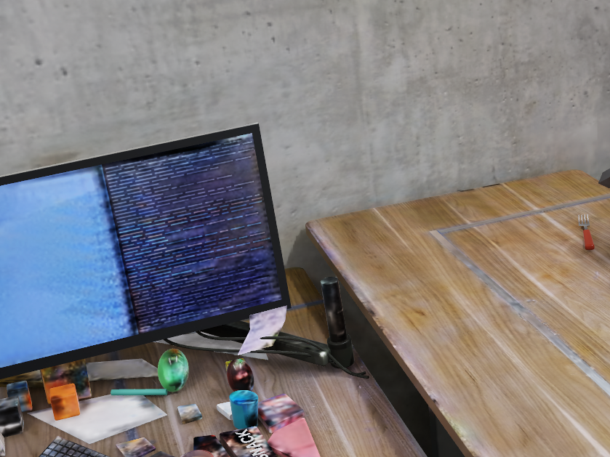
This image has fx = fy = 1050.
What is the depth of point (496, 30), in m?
2.561
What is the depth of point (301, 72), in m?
2.456
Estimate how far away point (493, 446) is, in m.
1.611
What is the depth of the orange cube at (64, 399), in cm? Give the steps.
Real span ~ 6.4 cm
Opposite edges: (61, 385), (68, 417)
Span in pixels = sqrt((68 - 61)**2 + (417 - 385)**2) = 33 px
Depth = focal length * real span / span in pixels = 1050 * 6.4 / 33 = 203.6 cm
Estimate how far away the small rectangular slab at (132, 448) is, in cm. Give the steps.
Real span ~ 5.3 cm
Opposite edges: (121, 454), (148, 441)
Span in pixels = sqrt((148 - 121)**2 + (454 - 441)**2) = 30 px
Depth = focal length * real span / span in pixels = 1050 * 5.3 / 30 = 185.5 cm
